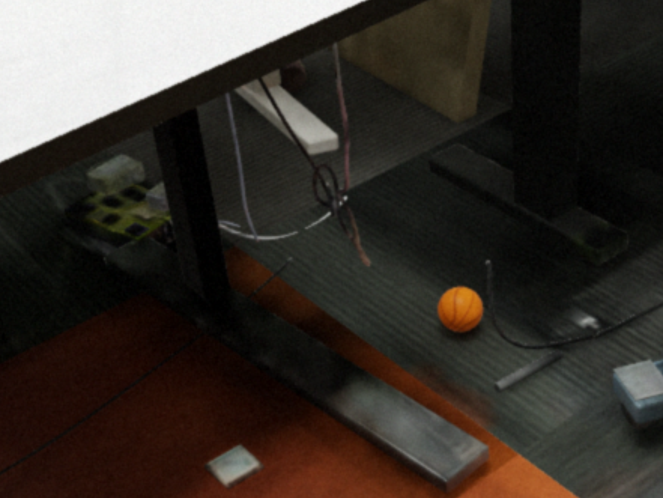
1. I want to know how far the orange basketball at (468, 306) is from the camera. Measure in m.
1.55
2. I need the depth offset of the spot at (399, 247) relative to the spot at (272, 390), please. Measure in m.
0.24
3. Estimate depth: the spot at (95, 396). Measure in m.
1.55
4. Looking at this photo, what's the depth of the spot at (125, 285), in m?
1.75
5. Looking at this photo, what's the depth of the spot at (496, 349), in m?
1.55
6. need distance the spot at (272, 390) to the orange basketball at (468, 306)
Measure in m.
0.28
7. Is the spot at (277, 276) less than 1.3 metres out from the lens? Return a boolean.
false
